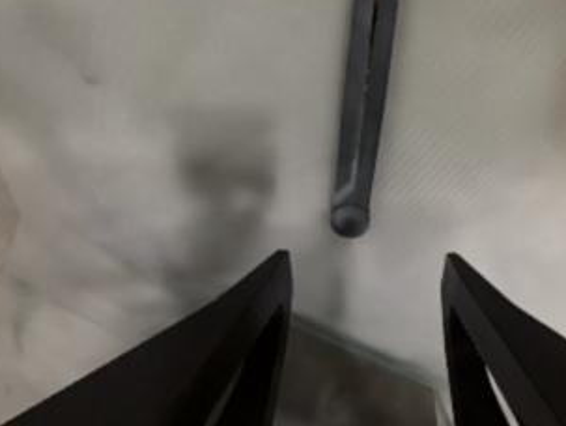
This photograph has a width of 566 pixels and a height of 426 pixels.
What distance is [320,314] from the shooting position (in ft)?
0.950

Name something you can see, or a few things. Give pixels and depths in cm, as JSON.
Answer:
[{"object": "dark grey dividers", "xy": [355, 198], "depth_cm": 22.2}]

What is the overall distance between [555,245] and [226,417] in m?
0.215

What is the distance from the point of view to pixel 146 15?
0.202m

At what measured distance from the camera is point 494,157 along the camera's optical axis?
202 millimetres

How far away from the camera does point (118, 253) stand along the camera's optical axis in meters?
0.286

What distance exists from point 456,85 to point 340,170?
0.222 feet

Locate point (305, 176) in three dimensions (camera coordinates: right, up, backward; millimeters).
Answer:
(16, 18, -230)

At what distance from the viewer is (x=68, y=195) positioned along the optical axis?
0.266m

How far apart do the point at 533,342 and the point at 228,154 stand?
0.189m

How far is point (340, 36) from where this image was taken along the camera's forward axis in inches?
7.40

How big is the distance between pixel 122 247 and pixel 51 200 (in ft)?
0.140

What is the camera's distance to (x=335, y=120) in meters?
0.209

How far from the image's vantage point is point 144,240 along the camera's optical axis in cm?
27.7

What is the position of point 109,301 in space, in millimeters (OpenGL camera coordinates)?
(-108, -62, -314)
